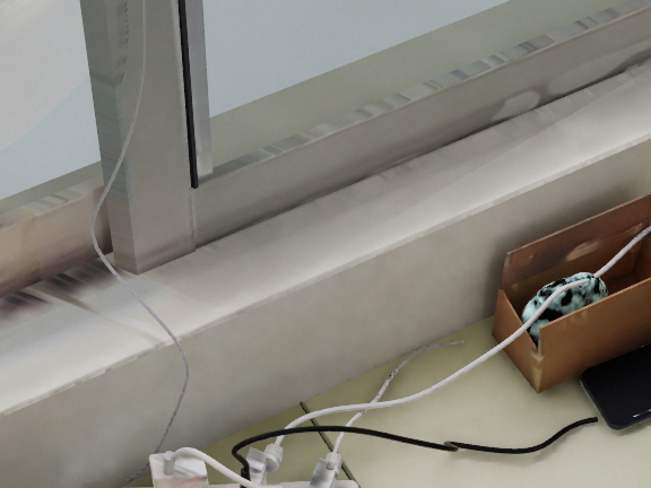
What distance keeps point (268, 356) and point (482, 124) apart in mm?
250

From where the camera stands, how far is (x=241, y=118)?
4.942ft

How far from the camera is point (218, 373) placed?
55.24 inches

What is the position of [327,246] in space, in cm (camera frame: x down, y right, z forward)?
(0.2, 0.1, 140.4)

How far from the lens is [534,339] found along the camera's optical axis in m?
1.463

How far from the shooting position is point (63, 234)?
1366 millimetres

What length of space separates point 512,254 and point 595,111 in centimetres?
14.0

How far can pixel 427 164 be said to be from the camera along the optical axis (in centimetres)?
145.8

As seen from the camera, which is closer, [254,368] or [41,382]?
[41,382]

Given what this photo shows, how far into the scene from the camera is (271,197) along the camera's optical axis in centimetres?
140.7

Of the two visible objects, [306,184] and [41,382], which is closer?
[41,382]

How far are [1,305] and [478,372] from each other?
384mm

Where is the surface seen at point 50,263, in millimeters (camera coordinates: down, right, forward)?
(15, -203, 1381)

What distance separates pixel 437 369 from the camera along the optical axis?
1.500 m

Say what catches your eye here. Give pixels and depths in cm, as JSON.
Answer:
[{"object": "white cord", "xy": [465, 371], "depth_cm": 143.2}]

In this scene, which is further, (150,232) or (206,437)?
(206,437)

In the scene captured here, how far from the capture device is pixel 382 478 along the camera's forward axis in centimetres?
143.4

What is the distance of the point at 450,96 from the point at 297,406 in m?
0.271
